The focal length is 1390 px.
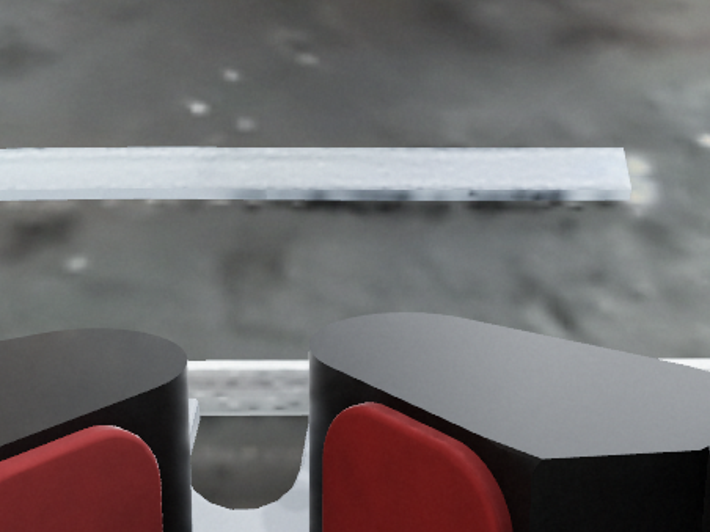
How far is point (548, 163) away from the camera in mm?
292

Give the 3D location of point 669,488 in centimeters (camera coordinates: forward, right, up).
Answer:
(14.3, 3.2, -2.3)

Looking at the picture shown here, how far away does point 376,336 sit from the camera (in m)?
0.174

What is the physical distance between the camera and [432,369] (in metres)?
0.163

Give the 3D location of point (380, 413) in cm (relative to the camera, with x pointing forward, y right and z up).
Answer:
(15.5, 0.3, -1.6)

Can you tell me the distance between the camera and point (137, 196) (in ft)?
0.937

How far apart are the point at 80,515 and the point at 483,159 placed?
6.41 inches

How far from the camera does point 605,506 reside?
0.467 feet

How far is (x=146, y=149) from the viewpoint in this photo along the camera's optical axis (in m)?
0.292

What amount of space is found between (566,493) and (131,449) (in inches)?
1.86

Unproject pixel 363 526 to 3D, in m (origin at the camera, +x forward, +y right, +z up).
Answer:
(0.160, 0.001, -0.030)

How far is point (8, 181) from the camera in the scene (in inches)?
11.18

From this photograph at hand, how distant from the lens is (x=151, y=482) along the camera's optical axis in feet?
0.511

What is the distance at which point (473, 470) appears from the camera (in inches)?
5.67

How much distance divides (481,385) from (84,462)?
45 mm
